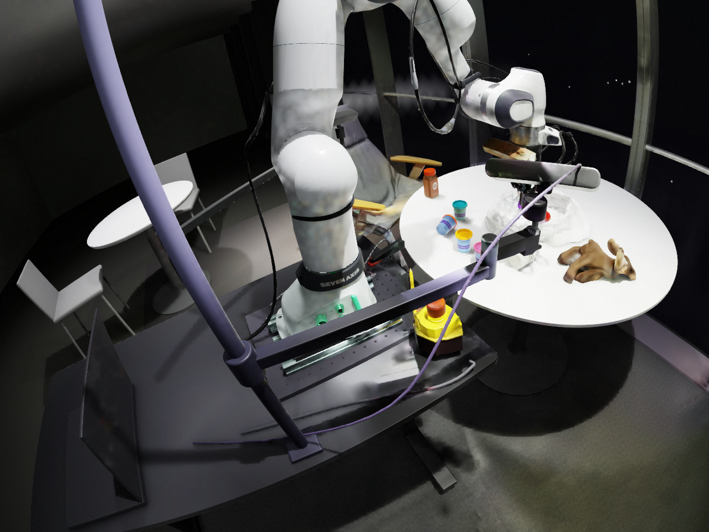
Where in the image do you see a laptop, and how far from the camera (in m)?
[96,429], 0.385 m

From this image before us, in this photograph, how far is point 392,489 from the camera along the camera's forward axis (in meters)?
1.058

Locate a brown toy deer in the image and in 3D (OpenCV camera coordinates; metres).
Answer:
[597, 265], at (0.627, -0.002, 0.719)

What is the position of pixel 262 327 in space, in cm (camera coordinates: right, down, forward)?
(-20.5, 13.6, 72.6)

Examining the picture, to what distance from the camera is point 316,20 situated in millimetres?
382

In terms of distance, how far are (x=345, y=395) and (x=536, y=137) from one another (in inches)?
27.26

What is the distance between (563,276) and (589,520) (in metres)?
0.921

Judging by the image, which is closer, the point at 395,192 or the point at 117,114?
the point at 117,114

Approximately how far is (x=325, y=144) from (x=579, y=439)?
1.395 metres

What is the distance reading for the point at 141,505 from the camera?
439 mm

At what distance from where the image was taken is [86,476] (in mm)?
470

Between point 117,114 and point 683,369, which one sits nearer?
point 117,114

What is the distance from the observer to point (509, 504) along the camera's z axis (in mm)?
907

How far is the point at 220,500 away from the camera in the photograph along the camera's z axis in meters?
0.461

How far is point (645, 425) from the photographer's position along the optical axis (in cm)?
94.2

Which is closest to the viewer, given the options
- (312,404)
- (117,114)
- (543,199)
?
(117,114)

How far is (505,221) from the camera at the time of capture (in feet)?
3.363

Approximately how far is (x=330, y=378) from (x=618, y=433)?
126.4cm

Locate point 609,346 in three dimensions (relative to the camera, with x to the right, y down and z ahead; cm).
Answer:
(126.3, 39.7, 131.7)
